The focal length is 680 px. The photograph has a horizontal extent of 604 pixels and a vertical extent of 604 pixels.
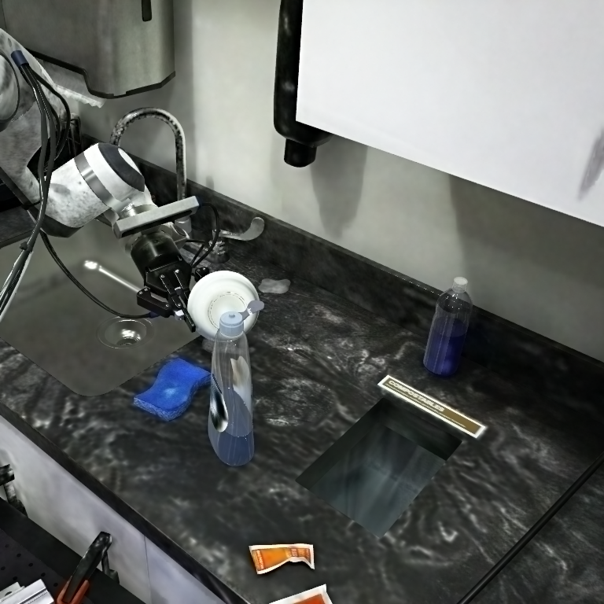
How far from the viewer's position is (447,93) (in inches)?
27.02

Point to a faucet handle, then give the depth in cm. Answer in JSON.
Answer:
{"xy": [250, 233], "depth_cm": 138.0}

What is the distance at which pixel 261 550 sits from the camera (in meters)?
0.847

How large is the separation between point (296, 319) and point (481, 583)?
61.4 centimetres

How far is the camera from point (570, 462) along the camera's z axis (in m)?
1.021

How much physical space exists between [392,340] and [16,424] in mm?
646

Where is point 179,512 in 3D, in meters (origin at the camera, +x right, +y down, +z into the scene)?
(-0.162, 0.278, 0.901)

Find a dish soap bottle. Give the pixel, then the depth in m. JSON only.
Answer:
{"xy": [226, 392], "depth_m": 0.896}

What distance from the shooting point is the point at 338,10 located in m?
0.724

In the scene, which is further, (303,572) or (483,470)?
(483,470)

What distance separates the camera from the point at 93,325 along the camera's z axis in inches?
57.51

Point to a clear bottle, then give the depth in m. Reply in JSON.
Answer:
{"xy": [440, 332], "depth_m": 1.112}

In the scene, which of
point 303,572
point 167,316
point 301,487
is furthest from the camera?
point 167,316

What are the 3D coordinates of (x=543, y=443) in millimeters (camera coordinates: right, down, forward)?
(373, 218, 1050)

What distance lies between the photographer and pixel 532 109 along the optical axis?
64.0 cm

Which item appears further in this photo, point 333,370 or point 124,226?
point 333,370

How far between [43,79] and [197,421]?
52.5 centimetres

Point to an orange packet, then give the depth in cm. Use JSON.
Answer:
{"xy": [278, 554], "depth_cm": 84.7}

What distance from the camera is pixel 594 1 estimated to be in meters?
0.570

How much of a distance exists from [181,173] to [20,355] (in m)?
0.487

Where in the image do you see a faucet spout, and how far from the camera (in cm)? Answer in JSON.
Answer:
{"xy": [178, 140], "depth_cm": 134.7}

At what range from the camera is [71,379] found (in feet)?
4.302

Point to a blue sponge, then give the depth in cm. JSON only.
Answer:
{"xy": [159, 399], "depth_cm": 104.3}
